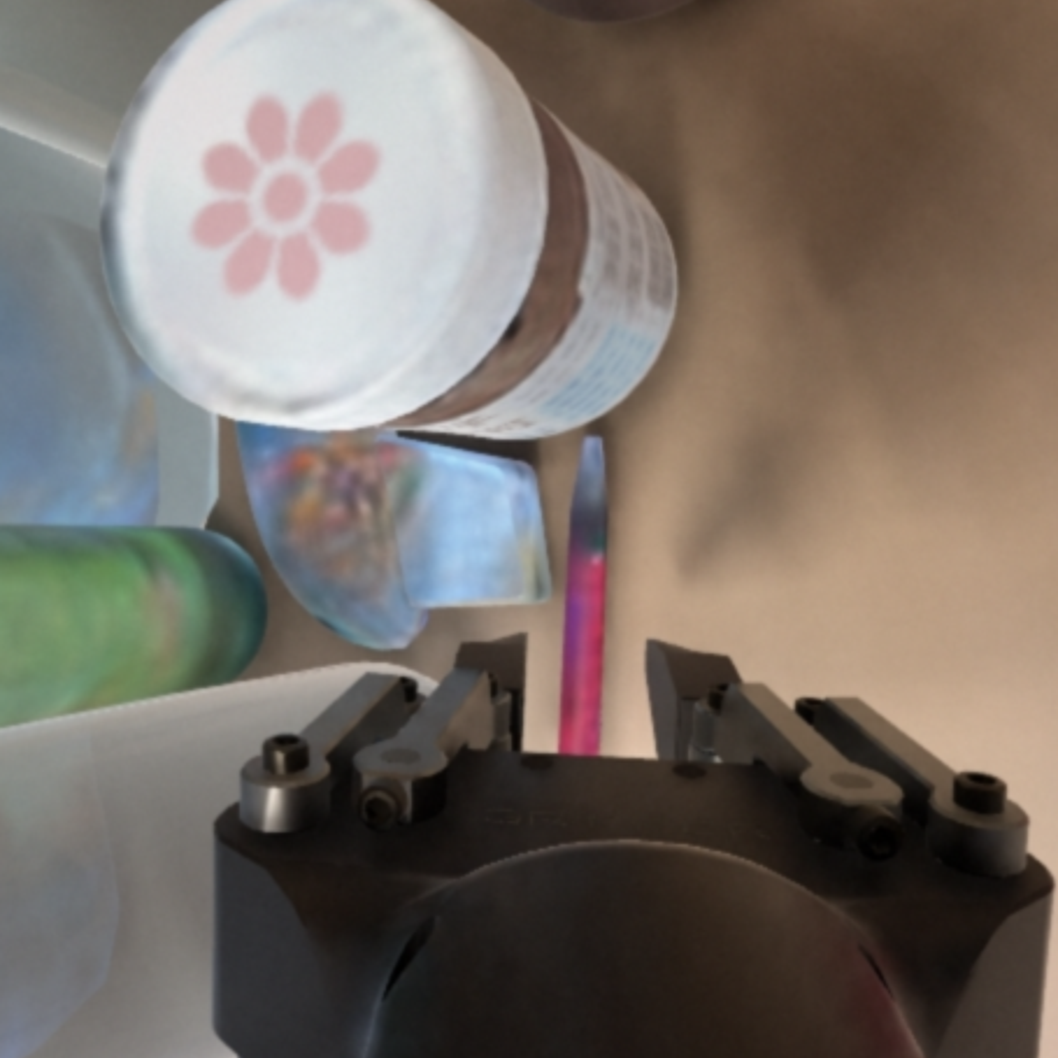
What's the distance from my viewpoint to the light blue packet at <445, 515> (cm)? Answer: 26.7 centimetres
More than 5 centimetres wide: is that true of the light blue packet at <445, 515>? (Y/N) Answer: N
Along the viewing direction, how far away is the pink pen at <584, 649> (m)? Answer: 0.253 metres
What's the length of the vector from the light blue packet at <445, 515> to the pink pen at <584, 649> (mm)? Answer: 48 millimetres
